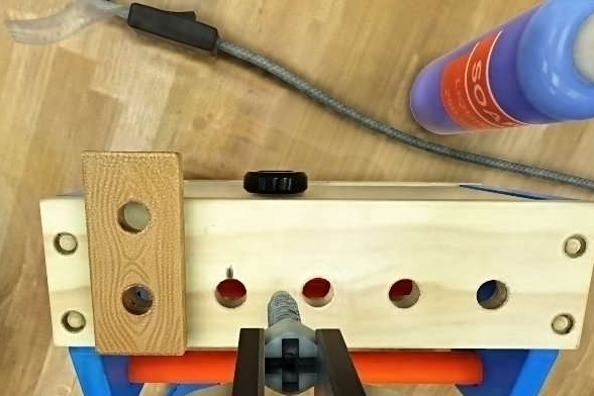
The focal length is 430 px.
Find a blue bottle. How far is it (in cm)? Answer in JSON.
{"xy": [465, 85], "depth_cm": 21.1}
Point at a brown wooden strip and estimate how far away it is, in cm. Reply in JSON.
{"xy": [163, 334], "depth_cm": 18.8}
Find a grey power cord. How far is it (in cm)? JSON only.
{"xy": [205, 40], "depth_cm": 26.7}
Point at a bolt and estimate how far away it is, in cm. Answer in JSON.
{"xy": [285, 378], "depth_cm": 11.9}
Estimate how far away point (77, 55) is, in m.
0.287
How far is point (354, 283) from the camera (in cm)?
19.4
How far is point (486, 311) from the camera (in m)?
0.197
